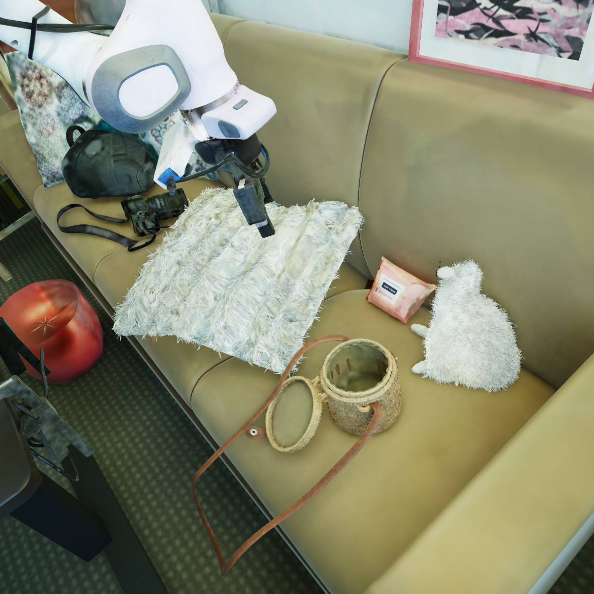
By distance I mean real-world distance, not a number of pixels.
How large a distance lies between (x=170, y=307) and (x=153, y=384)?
716 mm

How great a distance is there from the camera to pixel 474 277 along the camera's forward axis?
0.839m

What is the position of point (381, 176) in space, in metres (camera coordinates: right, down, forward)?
(0.175, -0.247, 1.012)

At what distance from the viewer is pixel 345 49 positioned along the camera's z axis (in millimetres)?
1055

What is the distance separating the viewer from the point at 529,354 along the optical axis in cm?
91.2

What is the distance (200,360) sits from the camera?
1081 millimetres

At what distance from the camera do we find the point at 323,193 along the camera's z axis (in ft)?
3.878

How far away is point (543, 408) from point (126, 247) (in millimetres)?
1197

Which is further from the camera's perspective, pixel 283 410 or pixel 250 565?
pixel 250 565

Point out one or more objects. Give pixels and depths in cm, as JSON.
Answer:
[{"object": "packet", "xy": [388, 288], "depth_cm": 104.5}, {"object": "small white fluffy toy", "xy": [463, 342], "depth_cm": 86.7}, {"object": "round wicker bag", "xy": [360, 401], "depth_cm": 77.7}, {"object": "dark grey bag", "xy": [101, 168], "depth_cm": 148.7}, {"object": "cream shaggy pillow", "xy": [239, 269], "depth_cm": 103.4}]

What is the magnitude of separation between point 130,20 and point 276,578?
3.767 feet

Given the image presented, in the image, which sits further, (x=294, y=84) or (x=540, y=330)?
(x=294, y=84)

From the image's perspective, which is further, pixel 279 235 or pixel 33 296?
pixel 33 296

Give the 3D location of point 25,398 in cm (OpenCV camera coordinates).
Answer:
(-40.8, 15.3, 74.3)

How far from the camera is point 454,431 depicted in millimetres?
836

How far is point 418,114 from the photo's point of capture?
2.995 feet

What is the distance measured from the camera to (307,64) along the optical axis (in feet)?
3.648

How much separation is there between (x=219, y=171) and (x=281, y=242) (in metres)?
0.698
